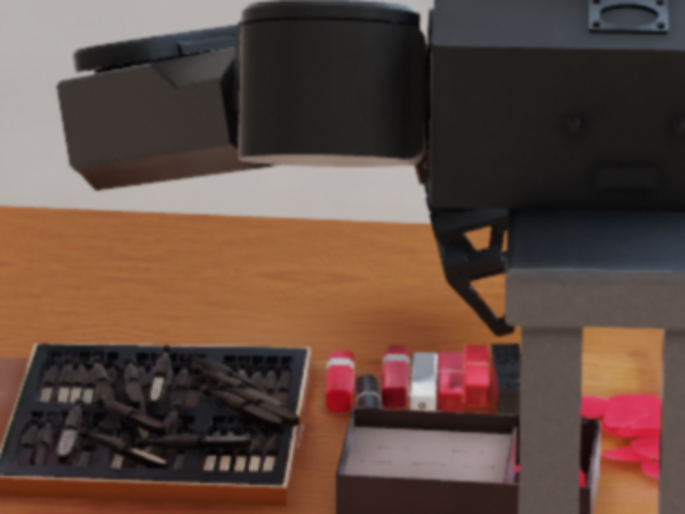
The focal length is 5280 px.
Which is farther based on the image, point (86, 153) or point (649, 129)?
point (86, 153)

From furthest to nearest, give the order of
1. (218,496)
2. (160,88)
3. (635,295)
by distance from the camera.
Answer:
(218,496)
(160,88)
(635,295)

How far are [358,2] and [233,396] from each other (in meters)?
0.731

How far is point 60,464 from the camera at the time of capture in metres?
4.095

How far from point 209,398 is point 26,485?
0.195 meters

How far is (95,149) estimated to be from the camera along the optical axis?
12.612 ft

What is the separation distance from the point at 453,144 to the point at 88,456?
70.5 cm

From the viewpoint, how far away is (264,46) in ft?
11.514

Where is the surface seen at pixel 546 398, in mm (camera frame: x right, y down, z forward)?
(134, 93, 3473)

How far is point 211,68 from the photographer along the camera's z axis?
363.8 centimetres

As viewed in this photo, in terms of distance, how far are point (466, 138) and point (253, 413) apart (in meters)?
0.698

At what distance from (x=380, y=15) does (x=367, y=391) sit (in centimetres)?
74.0

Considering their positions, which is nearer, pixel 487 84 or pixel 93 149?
pixel 487 84

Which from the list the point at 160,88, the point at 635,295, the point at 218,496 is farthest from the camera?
the point at 218,496

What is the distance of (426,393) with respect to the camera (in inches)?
164.88

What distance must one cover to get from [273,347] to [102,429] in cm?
20.0

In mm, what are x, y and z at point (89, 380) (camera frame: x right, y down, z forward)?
(-202, 99, 4224)

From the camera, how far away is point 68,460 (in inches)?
161.29

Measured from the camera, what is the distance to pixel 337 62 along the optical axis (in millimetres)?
3491

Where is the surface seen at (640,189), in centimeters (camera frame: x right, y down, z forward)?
(19.8, -4.5, 350.4)

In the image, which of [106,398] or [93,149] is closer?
[93,149]

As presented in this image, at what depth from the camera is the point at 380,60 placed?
350.1 centimetres

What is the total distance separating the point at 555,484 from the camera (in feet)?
11.480
